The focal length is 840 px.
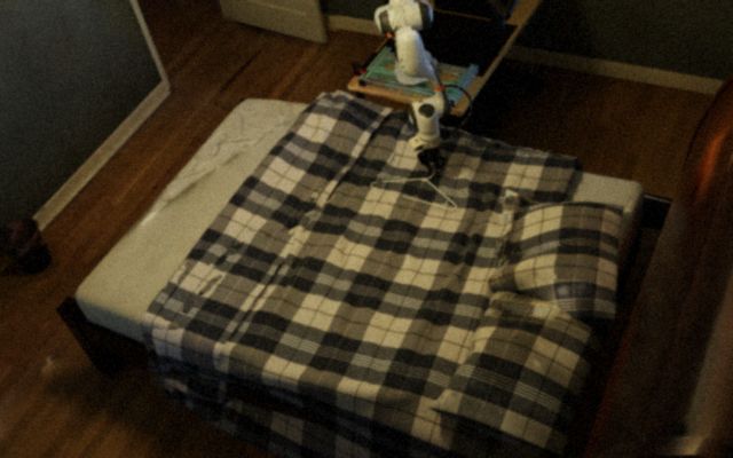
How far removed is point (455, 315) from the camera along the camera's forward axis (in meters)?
3.095

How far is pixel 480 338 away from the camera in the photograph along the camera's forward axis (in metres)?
2.899

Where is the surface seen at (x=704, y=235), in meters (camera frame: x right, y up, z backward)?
(1.016, -0.019, -2.509)

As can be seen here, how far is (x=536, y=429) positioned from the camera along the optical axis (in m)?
2.627

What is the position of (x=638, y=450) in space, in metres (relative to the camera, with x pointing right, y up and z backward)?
(0.665, -0.542, -2.043)

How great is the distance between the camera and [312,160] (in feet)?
12.408

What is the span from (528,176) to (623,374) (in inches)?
50.45

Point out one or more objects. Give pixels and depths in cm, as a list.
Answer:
- plaid pillow (566, 273): 293.7 cm

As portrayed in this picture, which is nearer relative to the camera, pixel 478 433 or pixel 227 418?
pixel 478 433

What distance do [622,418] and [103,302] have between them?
2.161 metres

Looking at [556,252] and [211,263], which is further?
[211,263]

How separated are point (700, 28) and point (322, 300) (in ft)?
8.665

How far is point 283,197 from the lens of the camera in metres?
3.659

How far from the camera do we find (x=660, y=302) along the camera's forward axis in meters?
2.494

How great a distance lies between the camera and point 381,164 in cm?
374.8

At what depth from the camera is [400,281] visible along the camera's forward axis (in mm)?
3285

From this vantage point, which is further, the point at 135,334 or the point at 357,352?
the point at 135,334

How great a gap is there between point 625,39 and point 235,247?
8.524 ft
